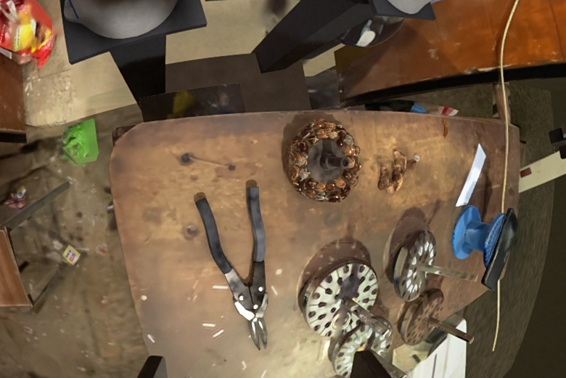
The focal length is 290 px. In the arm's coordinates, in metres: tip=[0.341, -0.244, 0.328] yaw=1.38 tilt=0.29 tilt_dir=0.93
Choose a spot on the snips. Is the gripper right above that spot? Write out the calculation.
Snips: pixel (257, 298)
Where the gripper would land: (191, 216)
Offset right in the picture ~ 0.094 m
Offset up in the picture ~ -0.128 m
Picture right, in the arm's axes = (cos(yaw), sin(yaw)) = (cos(1.38), sin(1.38)) = (0.190, 0.982)
Picture up, in the arm's axes = (-sin(yaw), cos(yaw)) = (-0.982, 0.190)
Move = offset right * picture right + offset up * picture up = 0.094 * (0.190, 0.982) + (-0.128) * (-0.982, 0.190) = (0.144, 0.068) m
Target = tip + move = (0.341, -0.244) + (0.144, 0.068) = (0.485, -0.176) m
Distance to move = sqrt(0.144**2 + 0.068**2) = 0.159 m
Lined up (within 0.02 m)? 0.159 >= 0.02, so no
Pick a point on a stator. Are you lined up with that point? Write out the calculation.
Stator: pixel (325, 146)
Where the gripper would land: (191, 216)
Offset right in the picture ~ 0.191 m
Offset up in the picture ~ 0.099 m
Picture right, in the arm's axes = (cos(yaw), sin(yaw)) = (cos(1.38), sin(1.38)) = (0.190, 0.982)
Picture up, in the arm's axes = (-sin(yaw), cos(yaw)) = (-0.982, 0.190)
Move = offset right * picture right + offset up * picture up = 0.191 * (0.190, 0.982) + 0.099 * (-0.982, 0.190) = (-0.061, 0.206) m
Target = tip + move = (0.341, -0.244) + (-0.061, 0.206) = (0.280, -0.038) m
Distance to move = sqrt((-0.061)**2 + 0.206**2) = 0.215 m
Lined up (within 0.02 m)? 0.215 >= 0.02, so no
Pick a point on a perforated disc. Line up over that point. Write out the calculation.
Perforated disc: pixel (346, 300)
Where the gripper would land: (191, 216)
Offset right in the picture ~ 0.239 m
Offset up in the picture ~ -0.144 m
Picture right, in the arm's axes = (cos(yaw), sin(yaw)) = (cos(1.38), sin(1.38)) = (0.190, 0.982)
Picture up, in the arm's axes = (-sin(yaw), cos(yaw)) = (-0.982, 0.190)
Move = offset right * picture right + offset up * picture up = 0.239 * (0.190, 0.982) + (-0.144) * (-0.982, 0.190) = (0.187, 0.207) m
Target = tip + move = (0.341, -0.244) + (0.187, 0.207) = (0.528, -0.037) m
Distance to move = sqrt(0.187**2 + 0.207**2) = 0.279 m
Lined up to begin with (within 0.02 m)? 0.279 >= 0.02, so no
